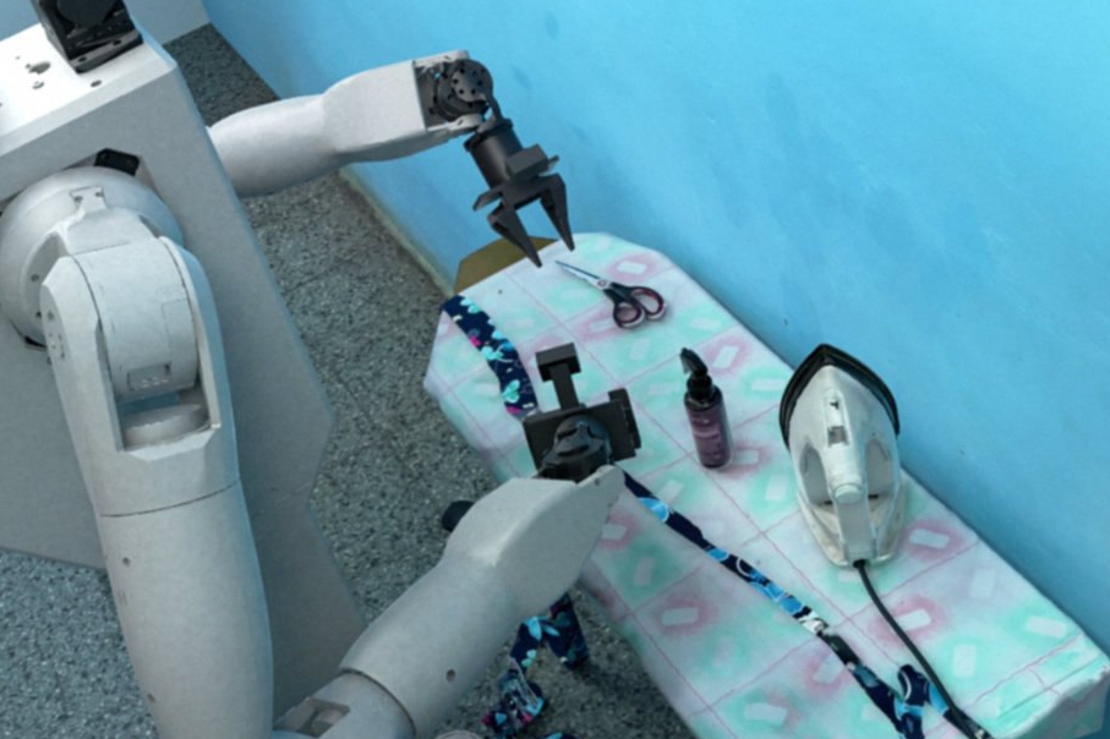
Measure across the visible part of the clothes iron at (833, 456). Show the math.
Real size: about 10.8 cm
Edges: (793, 464), (896, 444)
Size in pixels = sqrt((896 - 793)^2 + (464 - 444)^2) = 105 px
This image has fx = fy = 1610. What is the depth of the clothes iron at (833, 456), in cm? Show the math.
Distance from the camera = focal length * real size / size in pixels = 1610 * 10.8 / 105 = 165.6 cm
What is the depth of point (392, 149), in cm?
187.1
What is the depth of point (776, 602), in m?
1.668
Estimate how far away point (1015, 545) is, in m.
1.697
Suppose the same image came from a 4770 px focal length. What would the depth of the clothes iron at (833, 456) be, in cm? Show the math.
Distance from the camera = focal length * real size / size in pixels = 4770 * 10.8 / 105 = 490.6 cm
